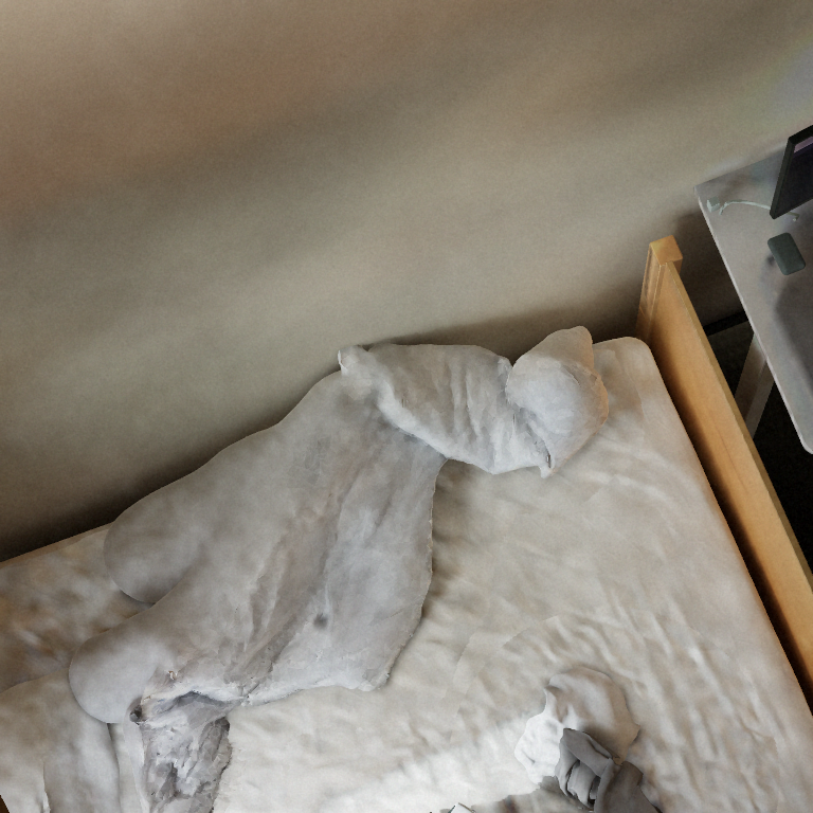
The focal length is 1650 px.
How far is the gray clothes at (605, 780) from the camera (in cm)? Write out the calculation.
Physical size ≈ 12.8 cm
Edge pixels: (587, 806), (617, 764)
Size in pixels = √((617 - 587)² + (806 - 764)²) = 52 px
Distance from the camera = focal length · physical size / size in pixels = 1650 · 12.8 / 52 = 406.2 cm
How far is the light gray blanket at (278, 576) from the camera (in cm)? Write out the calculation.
Physical size ≈ 154.1 cm
Edge pixels: (100, 720), (587, 330)
Size in pixels = √((587 - 100)² + (720 - 330)²) = 624 px
Distance from the camera = focal length · physical size / size in pixels = 1650 · 154.1 / 624 = 407.5 cm
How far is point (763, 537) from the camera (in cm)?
397.9
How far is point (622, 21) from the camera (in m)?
3.11
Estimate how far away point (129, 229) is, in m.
3.13
